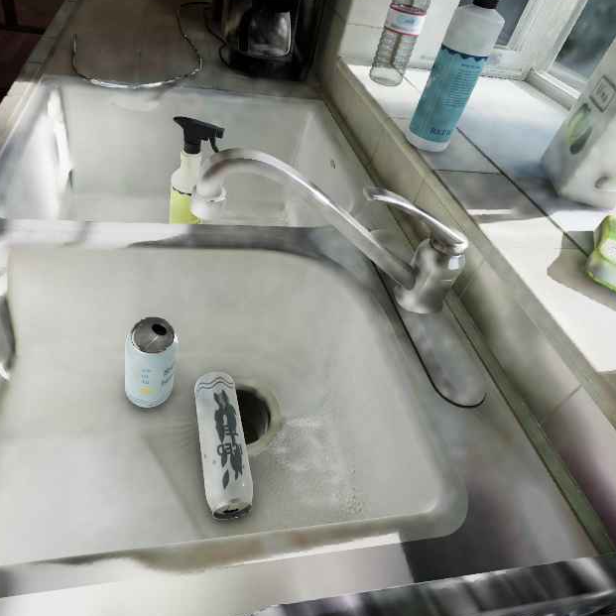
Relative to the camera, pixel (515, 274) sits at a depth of forty-eight centimetres.
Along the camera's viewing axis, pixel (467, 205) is fifty-five centimetres out.
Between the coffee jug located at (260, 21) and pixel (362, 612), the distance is ninety-nine centimetres.
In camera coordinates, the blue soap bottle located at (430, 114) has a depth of sixty centimetres.
